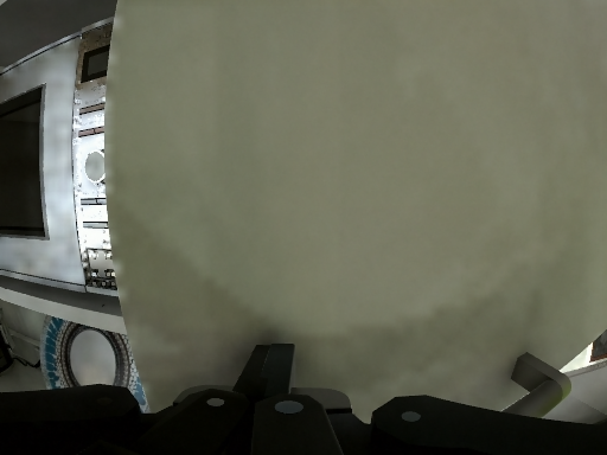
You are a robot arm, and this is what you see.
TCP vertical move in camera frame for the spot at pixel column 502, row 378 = down
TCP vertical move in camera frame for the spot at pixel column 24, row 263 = up
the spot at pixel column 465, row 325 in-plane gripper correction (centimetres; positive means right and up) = [8, 1]
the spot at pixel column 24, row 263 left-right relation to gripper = left
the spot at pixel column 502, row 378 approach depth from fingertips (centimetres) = 5
